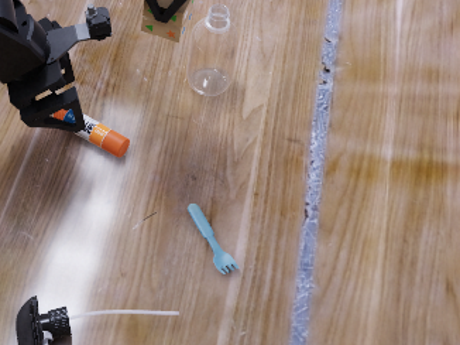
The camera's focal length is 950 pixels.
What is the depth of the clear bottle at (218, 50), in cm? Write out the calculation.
Real size ≈ 6.3 cm
Edge pixels: (189, 45), (236, 53)
Size in the image = √((236 - 189)² + (53 - 45)²) = 48 px
Distance = focal length · real size / size in the image = 950 · 6.3 / 48 = 124.7 cm
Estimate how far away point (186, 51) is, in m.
1.338
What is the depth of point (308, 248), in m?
1.154
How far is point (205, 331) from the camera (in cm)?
106.7
